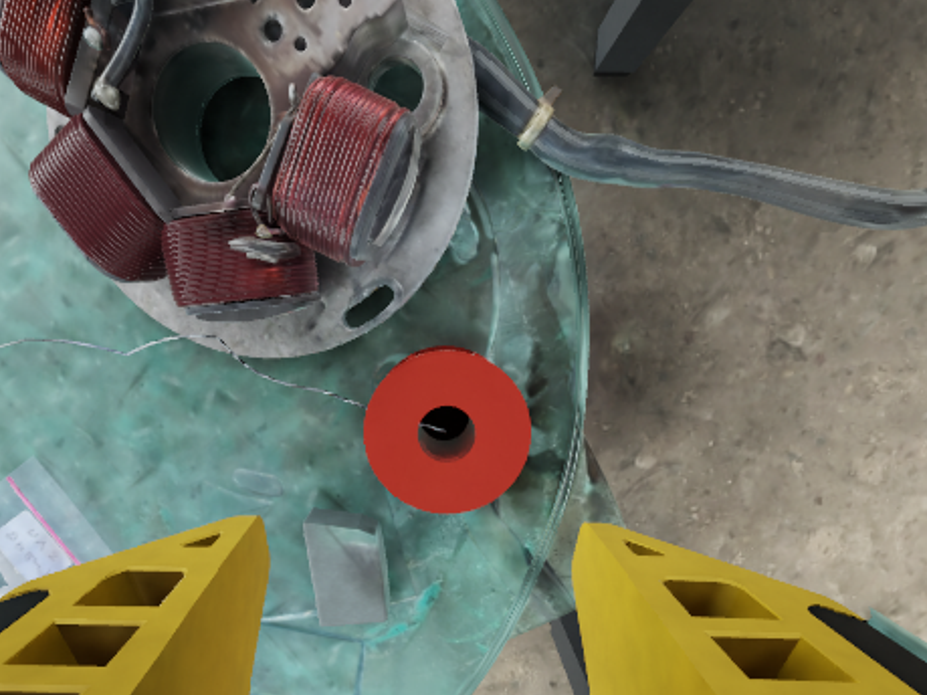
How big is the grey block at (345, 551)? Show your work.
Physical size: about 3.6 cm
Edges: (340, 511), (356, 624)
Size in pixels = sqrt((356 - 340)^2 + (624 - 511)^2) = 114 px
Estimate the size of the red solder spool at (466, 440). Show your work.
Physical size: about 4.6 cm
Edges: (373, 394), (521, 468)
Size in pixels = sqrt((521 - 373)^2 + (468 - 394)^2) = 165 px
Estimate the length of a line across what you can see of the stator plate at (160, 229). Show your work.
Physical size: about 10.5 cm
Edges: (48, 137), (476, 137)
Size in pixels = 476 - 48 = 428 px
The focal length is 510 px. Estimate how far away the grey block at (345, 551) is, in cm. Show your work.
Distance = focal length * physical size / size in pixels = 510 * 3.6 / 114 = 16.1 cm
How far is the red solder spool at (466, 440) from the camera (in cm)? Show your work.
Distance = focal length * physical size / size in pixels = 510 * 4.6 / 165 = 14.2 cm
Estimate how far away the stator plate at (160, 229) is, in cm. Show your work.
Distance = focal length * physical size / size in pixels = 510 * 10.5 / 428 = 12.5 cm
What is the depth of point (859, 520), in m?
0.63
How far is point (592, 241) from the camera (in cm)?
59.2
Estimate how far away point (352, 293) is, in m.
0.15
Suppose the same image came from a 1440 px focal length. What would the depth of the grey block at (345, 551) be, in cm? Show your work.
Distance = focal length * physical size / size in pixels = 1440 * 3.6 / 114 = 45.5 cm
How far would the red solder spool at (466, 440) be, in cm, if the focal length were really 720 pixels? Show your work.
Distance = focal length * physical size / size in pixels = 720 * 4.6 / 165 = 20.1 cm
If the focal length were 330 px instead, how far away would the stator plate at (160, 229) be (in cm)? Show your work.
Distance = focal length * physical size / size in pixels = 330 * 10.5 / 428 = 8.1 cm
